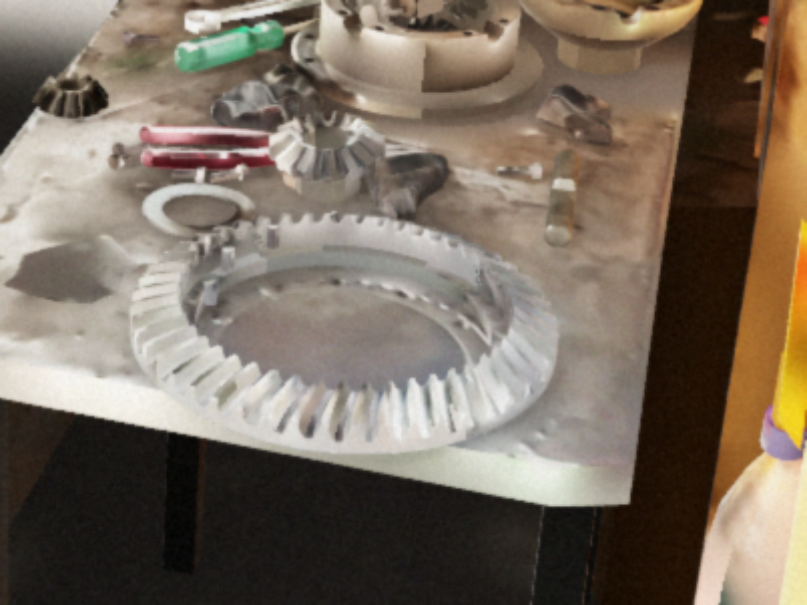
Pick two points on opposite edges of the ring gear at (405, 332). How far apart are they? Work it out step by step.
True size ~ 28.7 cm
Edges: (130, 332), (557, 332)
Size in pixels = 557 - 130 = 427 px
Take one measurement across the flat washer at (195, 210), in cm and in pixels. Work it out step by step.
True size ~ 8.4 cm
Edges: (143, 210), (254, 210)
Size in pixels = 254 - 143 = 111 px
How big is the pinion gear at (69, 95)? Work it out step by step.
True size ~ 5.8 cm
Edges: (36, 95), (107, 95)
Size in pixels = 107 - 36 = 71 px
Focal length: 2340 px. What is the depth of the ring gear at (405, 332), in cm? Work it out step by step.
Distance from the camera = focal length * true size / size in pixels = 2340 * 28.7 / 427 = 157.3 cm
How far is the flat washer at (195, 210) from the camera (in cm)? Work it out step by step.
Distance from the camera = focal length * true size / size in pixels = 2340 * 8.4 / 111 = 177.1 cm
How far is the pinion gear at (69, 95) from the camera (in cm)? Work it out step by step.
Distance from the camera = focal length * true size / size in pixels = 2340 * 5.8 / 71 = 191.2 cm
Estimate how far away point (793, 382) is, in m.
1.486
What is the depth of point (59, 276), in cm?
164.9
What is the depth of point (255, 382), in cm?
149.2
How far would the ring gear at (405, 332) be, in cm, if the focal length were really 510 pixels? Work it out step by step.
Distance from the camera = focal length * true size / size in pixels = 510 * 28.7 / 427 = 34.3 cm
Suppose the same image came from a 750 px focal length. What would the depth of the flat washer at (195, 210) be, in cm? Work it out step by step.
Distance from the camera = focal length * true size / size in pixels = 750 * 8.4 / 111 = 56.8 cm
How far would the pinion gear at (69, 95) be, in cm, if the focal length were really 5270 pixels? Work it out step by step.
Distance from the camera = focal length * true size / size in pixels = 5270 * 5.8 / 71 = 430.5 cm
